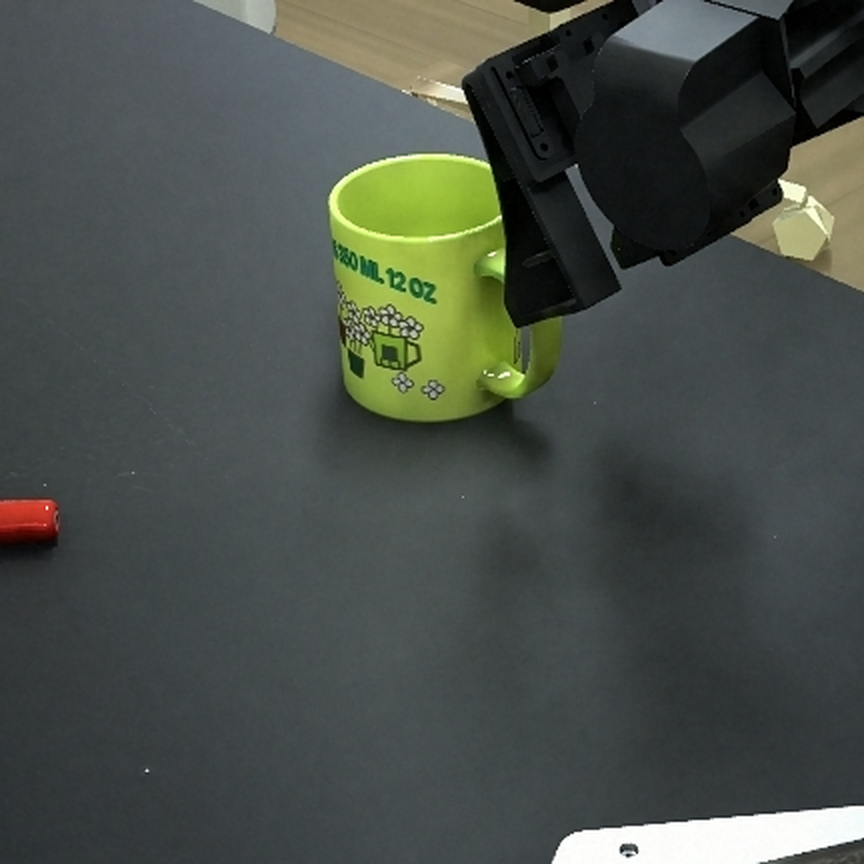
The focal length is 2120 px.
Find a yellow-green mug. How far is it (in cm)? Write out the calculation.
Pixel: (427, 327)
Endpoints: (435, 154), (458, 419)
Apparent span = √((458 - 435)² + (419 - 154)²) = 266 px
Real span ≈ 12.5 cm
Distance = focal length · real span / apparent span = 2120 · 12.5 / 266 = 99.6 cm
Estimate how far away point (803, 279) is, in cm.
106.5
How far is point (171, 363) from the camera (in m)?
1.02
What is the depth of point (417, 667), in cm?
82.2
